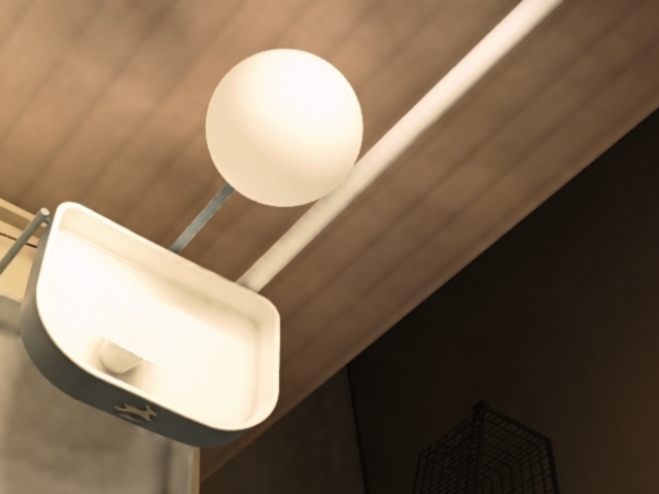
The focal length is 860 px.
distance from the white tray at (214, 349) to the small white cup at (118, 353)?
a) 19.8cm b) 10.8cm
a)
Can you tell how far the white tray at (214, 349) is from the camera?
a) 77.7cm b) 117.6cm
b)
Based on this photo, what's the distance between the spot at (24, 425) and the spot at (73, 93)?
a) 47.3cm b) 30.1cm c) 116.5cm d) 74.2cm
a)
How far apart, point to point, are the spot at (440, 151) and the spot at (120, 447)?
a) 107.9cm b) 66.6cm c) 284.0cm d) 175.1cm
b)
